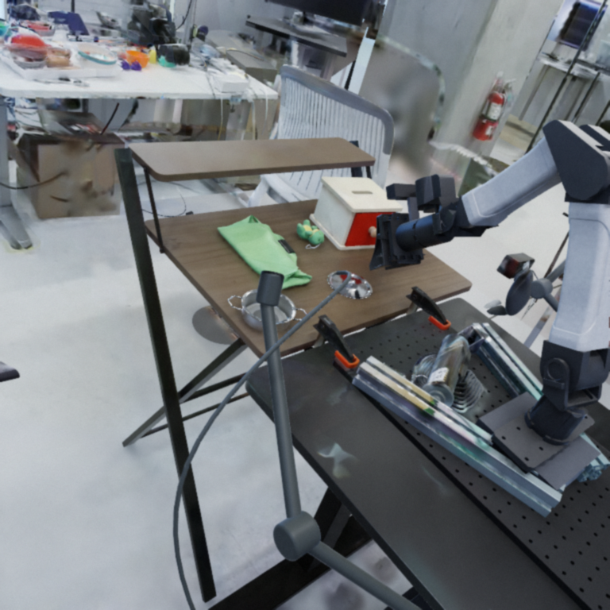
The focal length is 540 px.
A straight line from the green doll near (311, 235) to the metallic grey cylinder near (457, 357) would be 460 mm long.
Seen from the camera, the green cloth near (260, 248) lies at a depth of 1136 mm.
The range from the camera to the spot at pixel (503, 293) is 2872 mm.
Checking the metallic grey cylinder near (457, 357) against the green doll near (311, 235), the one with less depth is the metallic grey cylinder.
